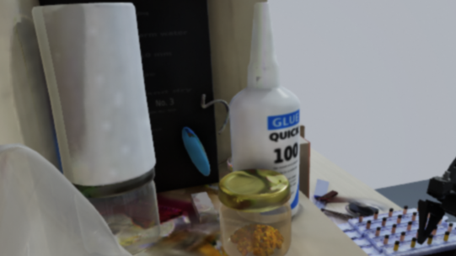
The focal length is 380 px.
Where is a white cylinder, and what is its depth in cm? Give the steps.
Pixel: (111, 103)
Opposite edges: (82, 3), (107, 185)
Apparent size = sqrt((107 - 82)^2 + (185 - 3)^2) = 184 px
Real size: about 9.7 cm
Depth = focal length * real size / apparent size = 380 * 9.7 / 184 = 20.0 cm
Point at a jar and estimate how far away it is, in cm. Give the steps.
Pixel: (249, 248)
Opposite edges: (221, 234), (291, 231)
Apparent size = sqrt((291 - 221)^2 + (234 - 231)^2) = 70 px
Real size: about 4.3 cm
Depth = focal length * real size / apparent size = 380 * 4.3 / 70 = 23.3 cm
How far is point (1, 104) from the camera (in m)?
0.158
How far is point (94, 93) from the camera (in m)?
0.203
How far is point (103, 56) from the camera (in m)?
0.200
